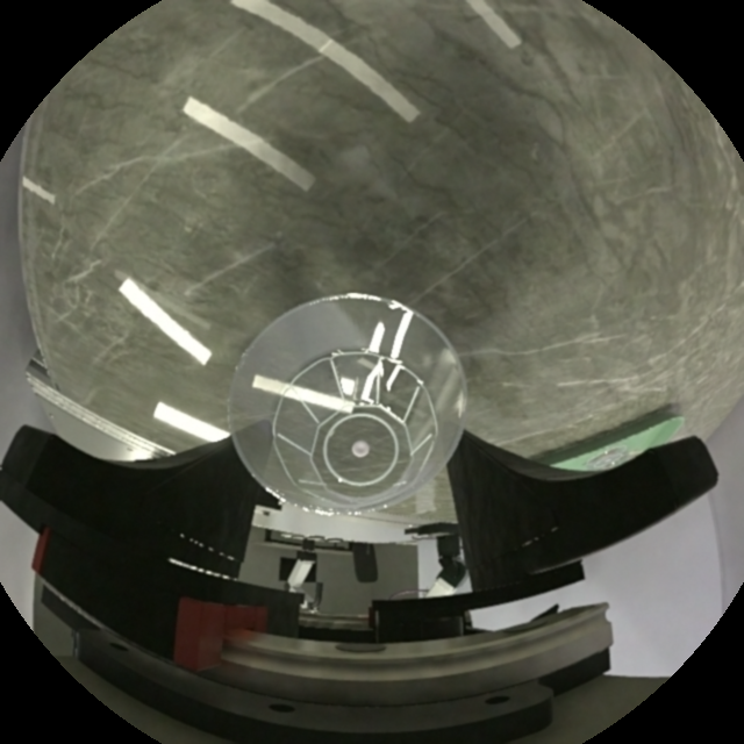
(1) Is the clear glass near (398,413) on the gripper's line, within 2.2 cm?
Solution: No
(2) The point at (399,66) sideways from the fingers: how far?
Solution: Laterally, the point at (399,66) lies away from the gripper tips by 1.6 cm to the right.
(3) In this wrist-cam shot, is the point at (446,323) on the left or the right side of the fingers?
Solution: To bring the tool in line with the point at (446,323), nudge it right.
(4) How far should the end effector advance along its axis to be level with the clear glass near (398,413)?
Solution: In the pointing direction, the distance still to close between the jaws and the clear glass near (398,413) is 2.3 cm.
